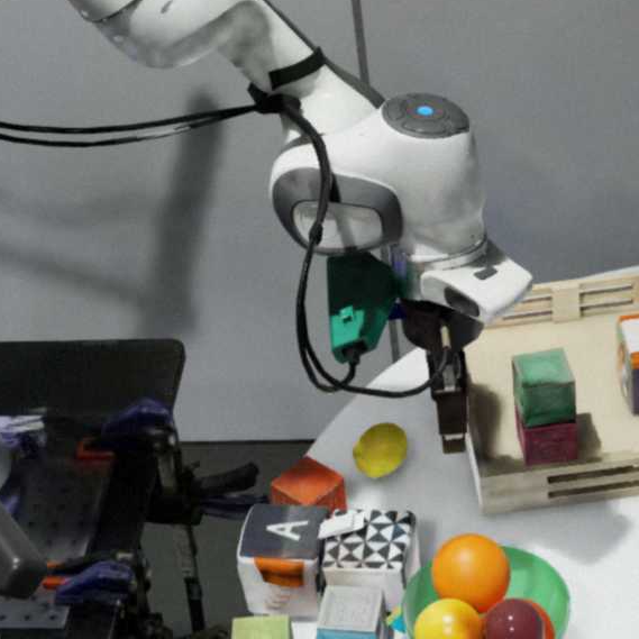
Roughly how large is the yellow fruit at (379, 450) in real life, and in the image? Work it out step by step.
Real span ≈ 6.1 cm
Edges: (360, 470), (401, 429)
Apparent span = √((401 - 360)² + (470 - 429)²) = 58 px
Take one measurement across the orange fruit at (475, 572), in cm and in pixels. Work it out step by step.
Real span ≈ 7.2 cm
Edges: (434, 556), (509, 585)
Apparent span = √((509 - 434)² + (585 - 556)²) = 80 px
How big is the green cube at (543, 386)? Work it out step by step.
Real span ≈ 7.3 cm
Edges: (538, 351), (550, 423)
Apparent span = √((550 - 538)² + (423 - 351)²) = 73 px
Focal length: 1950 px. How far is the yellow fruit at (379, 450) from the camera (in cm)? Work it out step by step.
Distance from the camera = focal length × real span / apparent span = 1950 × 6.1 / 58 = 205.1 cm
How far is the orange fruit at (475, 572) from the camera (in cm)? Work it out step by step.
Distance from the camera = focal length × real span / apparent span = 1950 × 7.2 / 80 = 175.5 cm
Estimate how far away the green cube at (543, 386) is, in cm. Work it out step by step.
Distance from the camera = focal length × real span / apparent span = 1950 × 7.3 / 73 = 195.0 cm
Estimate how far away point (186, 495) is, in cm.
207.8
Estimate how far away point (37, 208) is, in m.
2.93
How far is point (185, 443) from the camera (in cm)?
320.0
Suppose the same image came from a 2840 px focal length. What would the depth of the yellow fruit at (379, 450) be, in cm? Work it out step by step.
Distance from the camera = focal length × real span / apparent span = 2840 × 6.1 / 58 = 298.7 cm
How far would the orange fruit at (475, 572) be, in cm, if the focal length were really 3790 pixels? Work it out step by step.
Distance from the camera = focal length × real span / apparent span = 3790 × 7.2 / 80 = 341.1 cm
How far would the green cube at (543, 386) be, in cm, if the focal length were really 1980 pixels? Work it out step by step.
Distance from the camera = focal length × real span / apparent span = 1980 × 7.3 / 73 = 198.0 cm
